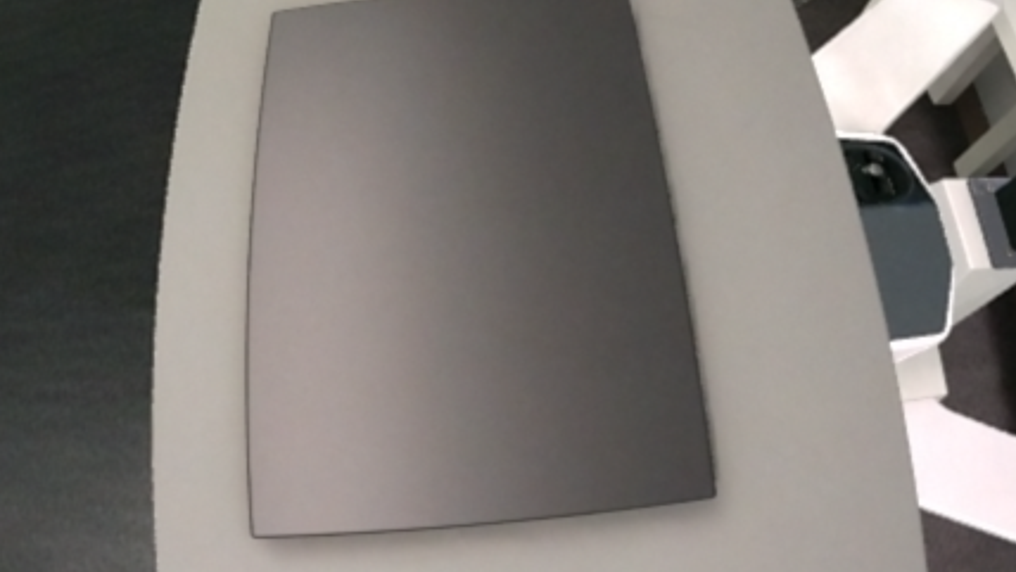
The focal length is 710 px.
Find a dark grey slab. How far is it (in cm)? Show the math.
Position in the image: (499, 255)
Edges: (246, 276), (678, 240)
Apparent span = sqrt((678 - 246)**2 + (276 - 240)**2) = 433 px
Physical span ~ 22.9 cm
Distance from the camera = focal length * physical span / apparent span = 710 * 22.9 / 433 = 37.5 cm
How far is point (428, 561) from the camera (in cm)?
33.3
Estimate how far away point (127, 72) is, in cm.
131.2
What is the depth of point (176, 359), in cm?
35.1
